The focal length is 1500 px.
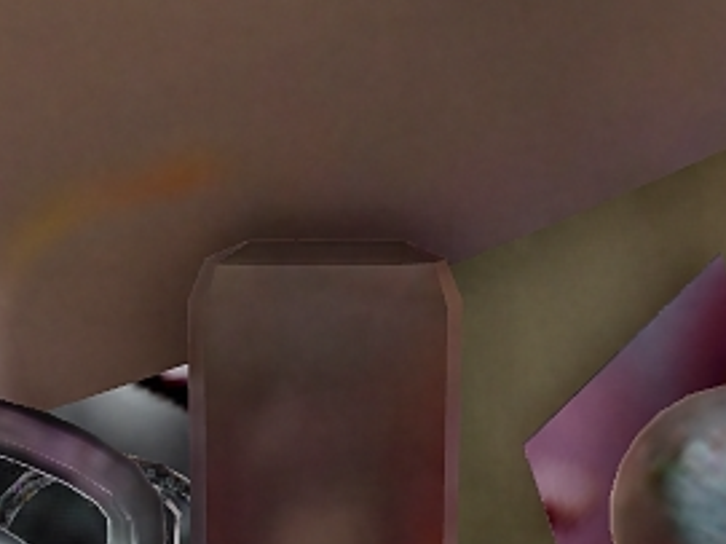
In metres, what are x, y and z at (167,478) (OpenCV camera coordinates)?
(-0.017, 0.018, 0.133)

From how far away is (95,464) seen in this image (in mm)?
128

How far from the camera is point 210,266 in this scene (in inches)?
4.87

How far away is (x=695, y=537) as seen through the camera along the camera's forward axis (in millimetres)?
134

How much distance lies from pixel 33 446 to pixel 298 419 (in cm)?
2.4

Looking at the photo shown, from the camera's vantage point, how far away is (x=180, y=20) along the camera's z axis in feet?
0.41

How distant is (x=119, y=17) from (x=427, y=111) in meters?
0.03

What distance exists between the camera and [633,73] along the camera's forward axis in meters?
0.13

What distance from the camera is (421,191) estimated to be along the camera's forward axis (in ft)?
0.43

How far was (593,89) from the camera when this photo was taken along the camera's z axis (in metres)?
0.13

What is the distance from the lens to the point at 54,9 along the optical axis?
0.12m

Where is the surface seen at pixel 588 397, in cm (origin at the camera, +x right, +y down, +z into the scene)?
(2.3, 1.3, 15.6)

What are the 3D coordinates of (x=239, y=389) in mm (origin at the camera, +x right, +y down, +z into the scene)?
(-10, 10, 122)

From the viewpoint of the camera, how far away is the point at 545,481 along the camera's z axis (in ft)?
0.52

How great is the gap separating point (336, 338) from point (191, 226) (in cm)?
1.7

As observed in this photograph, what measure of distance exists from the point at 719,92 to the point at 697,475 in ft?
0.11

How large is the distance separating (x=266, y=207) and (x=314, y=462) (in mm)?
22

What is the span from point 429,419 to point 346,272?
0.01 meters
